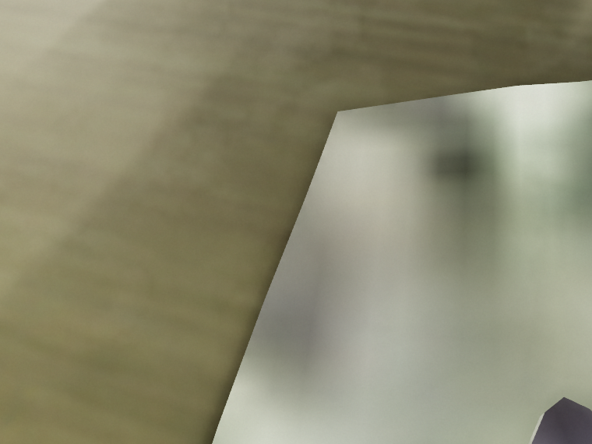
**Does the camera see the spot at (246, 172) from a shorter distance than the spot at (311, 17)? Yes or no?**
Yes

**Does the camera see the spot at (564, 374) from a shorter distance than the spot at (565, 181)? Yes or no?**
Yes

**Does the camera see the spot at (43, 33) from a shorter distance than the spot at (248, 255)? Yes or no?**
No

